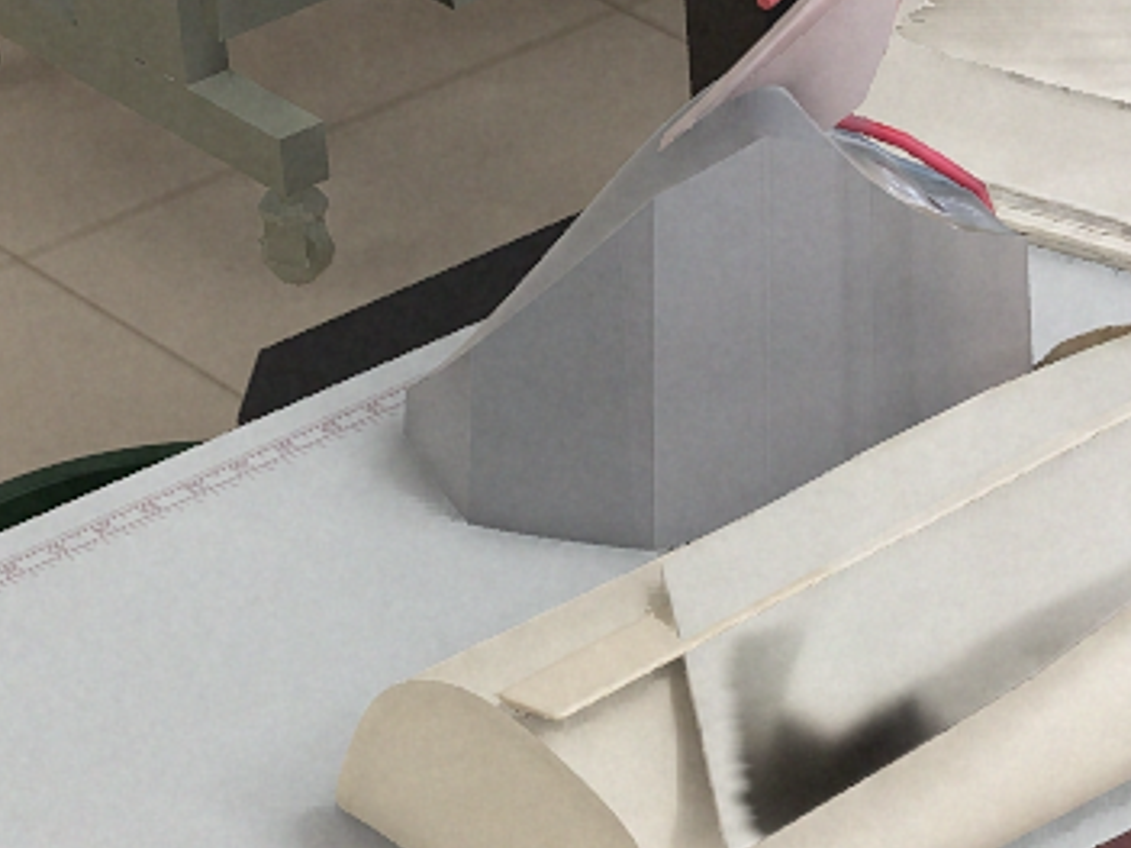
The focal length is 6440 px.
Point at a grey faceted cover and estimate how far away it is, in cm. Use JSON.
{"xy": [668, 291], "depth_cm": 294.2}
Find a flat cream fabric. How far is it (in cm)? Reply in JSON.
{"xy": [936, 104], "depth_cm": 329.0}
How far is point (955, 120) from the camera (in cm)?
327.2
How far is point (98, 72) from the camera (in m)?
4.893
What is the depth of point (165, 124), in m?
4.836
